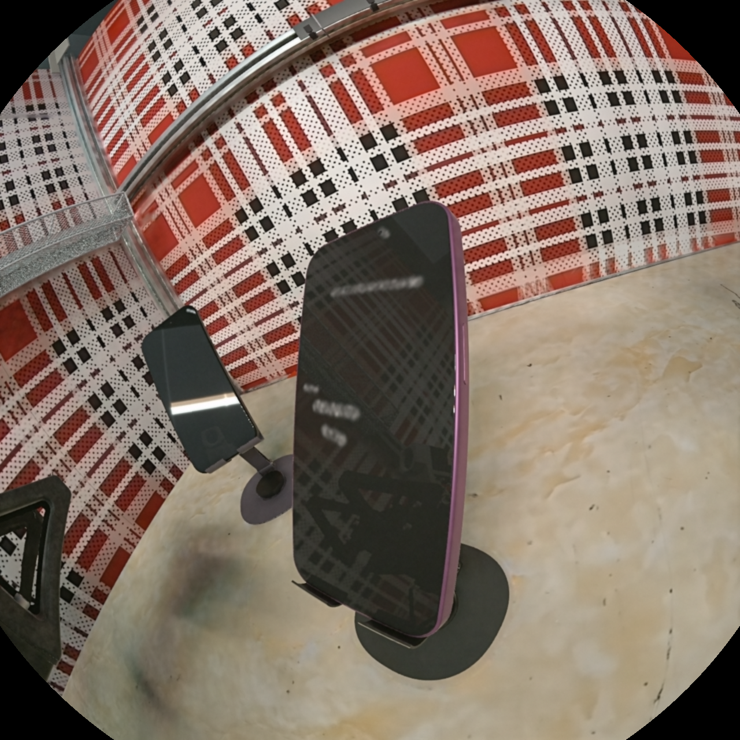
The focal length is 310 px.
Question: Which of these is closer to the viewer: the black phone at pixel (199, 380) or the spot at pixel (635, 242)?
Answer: the black phone at pixel (199, 380)

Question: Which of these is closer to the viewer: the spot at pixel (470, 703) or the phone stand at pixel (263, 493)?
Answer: the spot at pixel (470, 703)

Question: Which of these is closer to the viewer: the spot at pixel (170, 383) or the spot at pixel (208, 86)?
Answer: the spot at pixel (170, 383)

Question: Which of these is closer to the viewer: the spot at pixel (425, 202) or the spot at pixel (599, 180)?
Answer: the spot at pixel (425, 202)

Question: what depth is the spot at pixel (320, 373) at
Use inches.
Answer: 4.6 in

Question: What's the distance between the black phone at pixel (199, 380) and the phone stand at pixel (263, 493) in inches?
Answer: 4.7 in

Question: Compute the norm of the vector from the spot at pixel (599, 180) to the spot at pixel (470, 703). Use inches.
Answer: 21.7 in

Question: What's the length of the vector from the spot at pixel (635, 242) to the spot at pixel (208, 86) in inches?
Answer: 27.3 in

